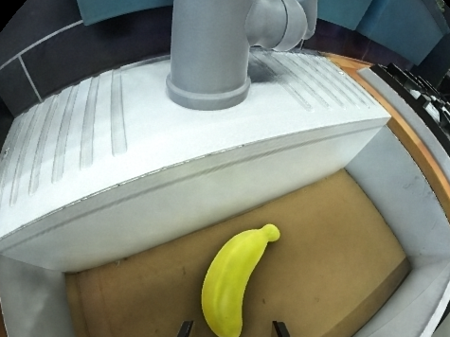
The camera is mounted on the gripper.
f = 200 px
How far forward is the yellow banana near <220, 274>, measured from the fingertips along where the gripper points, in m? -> 0.013
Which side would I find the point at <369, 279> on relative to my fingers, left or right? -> right
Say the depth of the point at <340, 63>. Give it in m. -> 0.170
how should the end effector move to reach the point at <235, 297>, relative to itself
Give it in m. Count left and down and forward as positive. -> (-0.001, -0.024, +0.008)
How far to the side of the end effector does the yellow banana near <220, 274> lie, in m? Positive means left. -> +0.008
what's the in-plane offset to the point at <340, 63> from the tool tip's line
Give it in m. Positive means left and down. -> (-0.124, -0.247)
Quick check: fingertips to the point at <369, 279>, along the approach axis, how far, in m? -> 0.041
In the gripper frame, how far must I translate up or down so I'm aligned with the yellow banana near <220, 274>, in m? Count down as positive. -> -0.039
